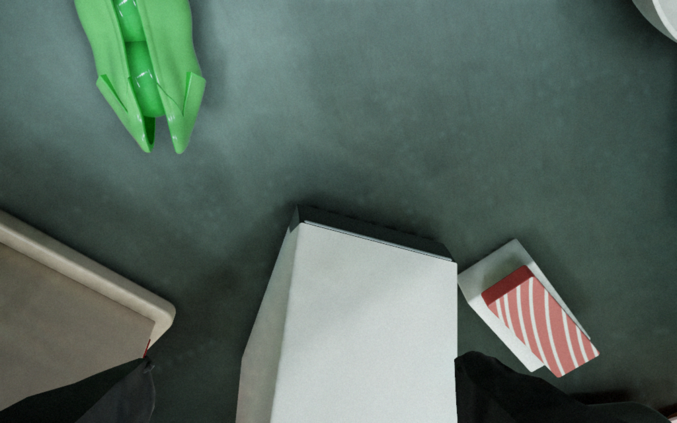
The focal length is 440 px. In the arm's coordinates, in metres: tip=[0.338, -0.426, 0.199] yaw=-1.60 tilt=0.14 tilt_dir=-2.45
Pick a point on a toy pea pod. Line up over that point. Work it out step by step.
Toy pea pod: pixel (165, 28)
Going straight down, the gripper lands at: (295, 142)
Error right in the picture ≈ -0.038 m
Error up in the picture ≈ 0.048 m
Picture right, in the arm's axes = (cos(yaw), sin(yaw)) = (cos(-1.60), sin(-1.60)) = (-0.029, -1.000)
Picture up, in the arm's axes = (-sin(yaw), cos(yaw)) = (1.000, -0.029)
Move = error right × picture right + error up × picture up = -0.038 × (-0.029, -1.000) + 0.048 × (1.000, -0.029) = (0.049, 0.037) m
Target = tip + move = (0.338, -0.426) + (0.049, 0.037) = (0.387, -0.389) m
Distance to move = √(0.049² + 0.037²) = 0.061 m
Already lined up (within 0.02 m)? 0.061 ≥ 0.02, so no
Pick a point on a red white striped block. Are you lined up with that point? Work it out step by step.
Red white striped block: pixel (568, 342)
Going straight down, the gripper lands at: (295, 142)
Error right in the picture ≈ 0.129 m
Error up in the picture ≈ -0.096 m
Picture right, in the arm's axes = (cos(yaw), sin(yaw)) = (cos(-1.60), sin(-1.60)) = (-0.029, -1.000)
Picture up, in the arm's axes = (-sin(yaw), cos(yaw)) = (1.000, -0.029)
Move = error right × picture right + error up × picture up = 0.129 × (-0.029, -1.000) + (-0.096) × (1.000, -0.029) = (-0.100, -0.126) m
Target = tip + move = (0.338, -0.426) + (-0.100, -0.126) = (0.238, -0.552) m
Distance to move = √((-0.100)² + (-0.126)²) = 0.161 m
Lined up (within 0.02 m)? 0.161 ≥ 0.02, so no
